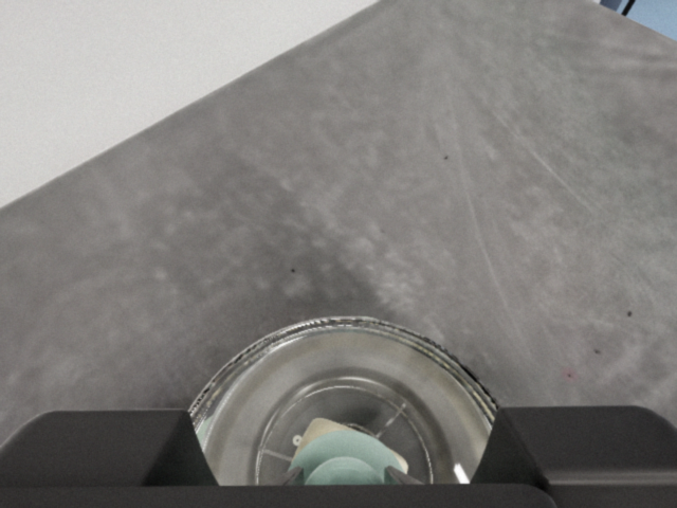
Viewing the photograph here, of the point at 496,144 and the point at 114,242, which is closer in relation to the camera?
the point at 114,242

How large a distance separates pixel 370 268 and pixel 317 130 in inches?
7.84

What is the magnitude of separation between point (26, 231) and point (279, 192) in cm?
28.4

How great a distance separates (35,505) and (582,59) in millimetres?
677

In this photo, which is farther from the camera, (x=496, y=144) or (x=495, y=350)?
(x=496, y=144)

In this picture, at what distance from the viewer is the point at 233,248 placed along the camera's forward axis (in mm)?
422

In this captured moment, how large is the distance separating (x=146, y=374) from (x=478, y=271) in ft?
1.09

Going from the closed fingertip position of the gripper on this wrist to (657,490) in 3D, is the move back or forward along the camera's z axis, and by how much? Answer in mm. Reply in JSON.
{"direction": "back", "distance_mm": 106}

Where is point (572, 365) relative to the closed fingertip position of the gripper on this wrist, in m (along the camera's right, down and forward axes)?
(0.209, 0.018, 0.209)

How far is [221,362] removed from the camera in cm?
36.7

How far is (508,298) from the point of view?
1.264 ft

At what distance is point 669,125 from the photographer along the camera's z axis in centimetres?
47.8

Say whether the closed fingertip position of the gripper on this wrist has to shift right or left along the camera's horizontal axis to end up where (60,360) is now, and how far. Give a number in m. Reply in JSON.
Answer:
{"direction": "left", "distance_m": 0.262}

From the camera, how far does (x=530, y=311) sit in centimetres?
37.9

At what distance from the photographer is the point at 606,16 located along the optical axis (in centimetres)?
57.6

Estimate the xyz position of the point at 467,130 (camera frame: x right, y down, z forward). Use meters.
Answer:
(0.157, -0.151, 0.486)

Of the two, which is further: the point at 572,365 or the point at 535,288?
the point at 535,288

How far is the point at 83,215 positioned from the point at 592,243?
1.817 feet

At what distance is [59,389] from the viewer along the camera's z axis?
36.1 centimetres

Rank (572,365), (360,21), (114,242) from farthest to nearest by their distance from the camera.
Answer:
(360,21) → (114,242) → (572,365)

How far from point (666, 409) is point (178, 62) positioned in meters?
0.62

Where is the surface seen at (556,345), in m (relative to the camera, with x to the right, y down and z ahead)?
(0.200, 0.084, 0.363)

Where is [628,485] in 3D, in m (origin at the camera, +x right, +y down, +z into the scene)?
(0.029, 0.023, 0.039)

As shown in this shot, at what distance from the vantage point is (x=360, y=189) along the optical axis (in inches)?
17.75

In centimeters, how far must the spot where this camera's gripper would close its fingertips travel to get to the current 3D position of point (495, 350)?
26.0

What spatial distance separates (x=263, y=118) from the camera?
0.51 meters

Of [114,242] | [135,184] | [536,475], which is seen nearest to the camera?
[536,475]
